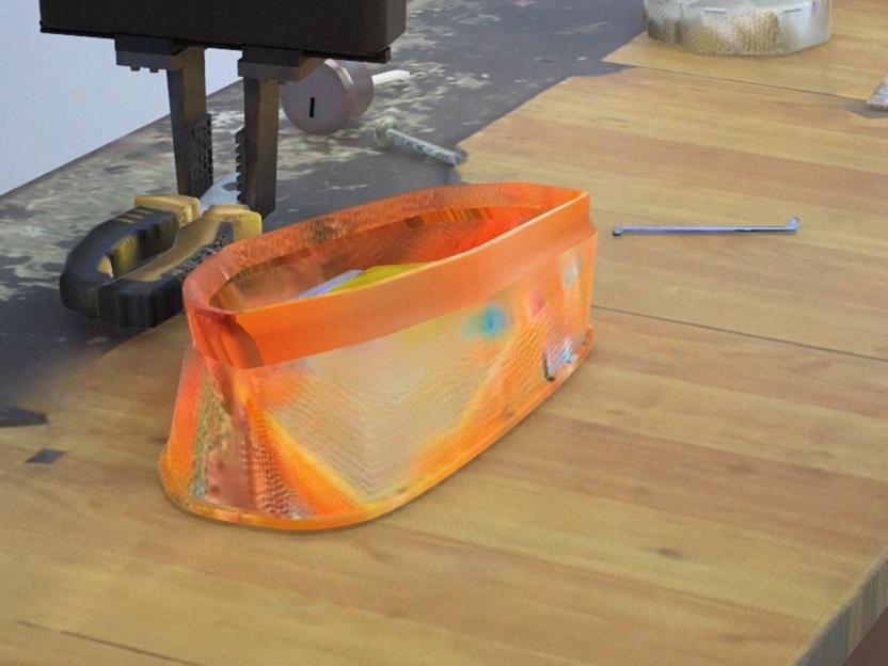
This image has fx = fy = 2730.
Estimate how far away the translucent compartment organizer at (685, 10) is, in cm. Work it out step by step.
Physical size ≈ 9.5 cm
Edge pixels: (643, 7), (831, 7)
Size in the image = 831 - 643 = 188 px
Depth = focal length · physical size / size in the image = 2730 · 9.5 / 188 = 138.0 cm
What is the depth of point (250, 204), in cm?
108.8
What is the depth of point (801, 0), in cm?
136.7
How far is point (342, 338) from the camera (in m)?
0.856
